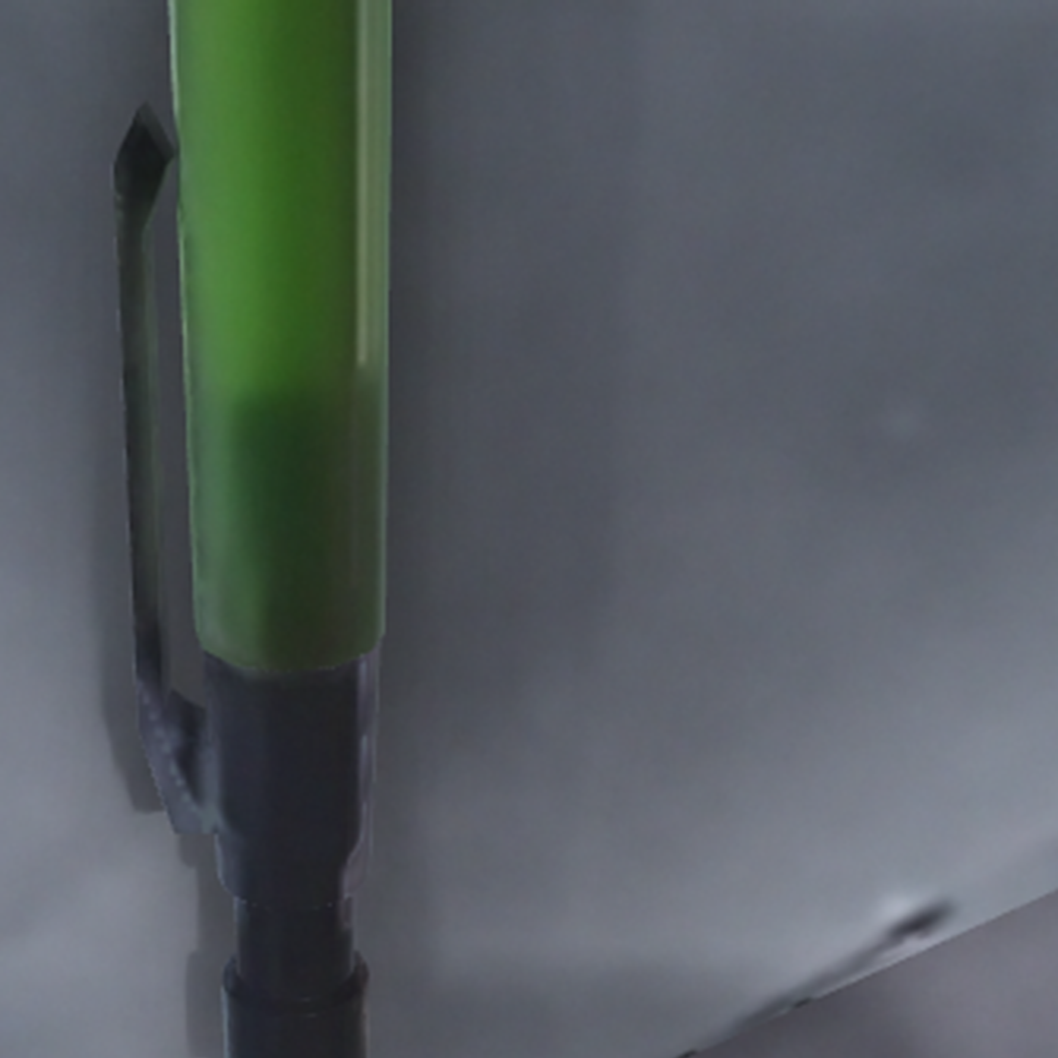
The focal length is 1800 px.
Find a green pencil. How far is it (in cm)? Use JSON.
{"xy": [314, 273], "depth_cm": 10.2}
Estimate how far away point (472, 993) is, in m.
0.136
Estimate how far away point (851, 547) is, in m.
0.121
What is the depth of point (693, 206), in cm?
11.1
